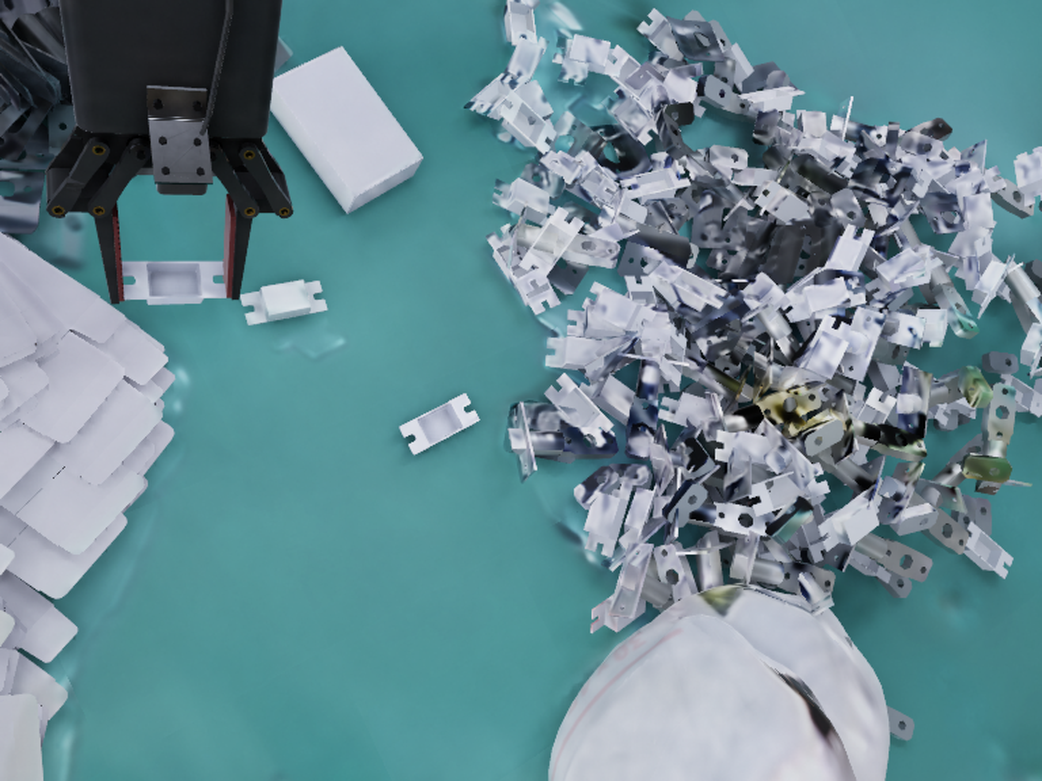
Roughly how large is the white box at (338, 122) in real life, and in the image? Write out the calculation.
Real size ≈ 11.5 cm
Edges: (297, 66), (387, 189)
Size in the image = sqrt((387 - 297)^2 + (189 - 66)^2) = 152 px
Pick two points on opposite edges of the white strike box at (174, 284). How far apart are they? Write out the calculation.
Real size ≈ 2.7 cm
Edges: (174, 262), (174, 303)
Size in the image = 303 - 262 = 41 px
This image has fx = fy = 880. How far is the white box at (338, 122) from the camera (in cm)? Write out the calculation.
Depth = focal length * real size / size in the image = 880 * 11.5 / 152 = 66.6 cm
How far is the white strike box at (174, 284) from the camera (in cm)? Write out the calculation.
Depth = focal length * real size / size in the image = 880 * 2.7 / 41 = 58.0 cm
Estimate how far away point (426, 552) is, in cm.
68.0
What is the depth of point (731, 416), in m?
0.727
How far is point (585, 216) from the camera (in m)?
0.775
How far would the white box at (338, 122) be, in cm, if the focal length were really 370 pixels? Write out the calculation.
Depth = focal length * real size / size in the image = 370 * 11.5 / 152 = 28.0 cm
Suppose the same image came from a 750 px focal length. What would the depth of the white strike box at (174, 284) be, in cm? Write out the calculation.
Depth = focal length * real size / size in the image = 750 * 2.7 / 41 = 49.4 cm
